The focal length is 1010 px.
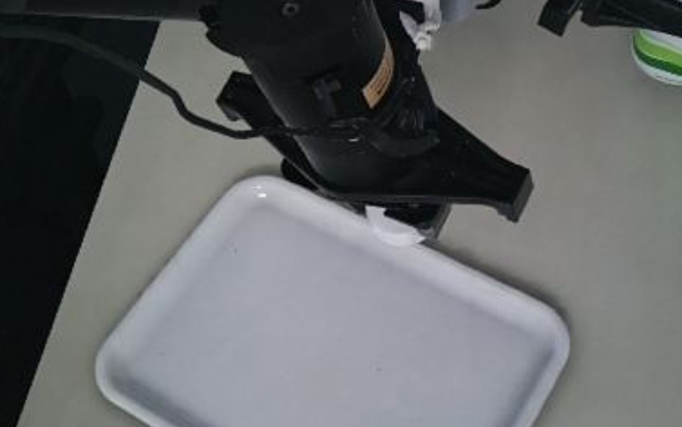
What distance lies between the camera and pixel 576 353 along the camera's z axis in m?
0.642

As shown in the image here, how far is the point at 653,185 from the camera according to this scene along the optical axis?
0.710 metres

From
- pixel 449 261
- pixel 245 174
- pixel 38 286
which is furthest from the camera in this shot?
pixel 38 286

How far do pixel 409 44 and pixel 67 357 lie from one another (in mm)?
350

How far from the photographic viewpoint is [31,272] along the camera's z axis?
1.090m

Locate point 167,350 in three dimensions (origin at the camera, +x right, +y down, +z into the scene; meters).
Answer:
(-0.114, 0.089, 0.661)

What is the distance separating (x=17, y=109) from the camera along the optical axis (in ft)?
2.660

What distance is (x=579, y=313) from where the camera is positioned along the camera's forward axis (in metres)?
0.657

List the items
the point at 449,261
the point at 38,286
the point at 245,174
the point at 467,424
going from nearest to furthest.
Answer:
the point at 467,424, the point at 449,261, the point at 245,174, the point at 38,286

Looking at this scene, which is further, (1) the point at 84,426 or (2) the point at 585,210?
(2) the point at 585,210

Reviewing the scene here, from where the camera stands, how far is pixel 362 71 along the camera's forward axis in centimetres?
39.8

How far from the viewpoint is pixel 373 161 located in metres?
0.451

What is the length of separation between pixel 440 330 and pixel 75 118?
0.676 m

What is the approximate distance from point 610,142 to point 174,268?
1.068 ft

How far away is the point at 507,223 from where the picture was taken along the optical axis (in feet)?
2.299

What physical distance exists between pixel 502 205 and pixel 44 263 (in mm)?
898

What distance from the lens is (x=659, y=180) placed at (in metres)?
0.712

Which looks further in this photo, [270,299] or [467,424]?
[270,299]

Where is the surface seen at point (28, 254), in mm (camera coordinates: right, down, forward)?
(-335, 44, 1080)

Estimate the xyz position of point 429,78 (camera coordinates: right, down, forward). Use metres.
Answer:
(0.069, -0.105, 0.781)

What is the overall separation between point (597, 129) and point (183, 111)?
1.525ft

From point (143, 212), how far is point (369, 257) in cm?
17.0
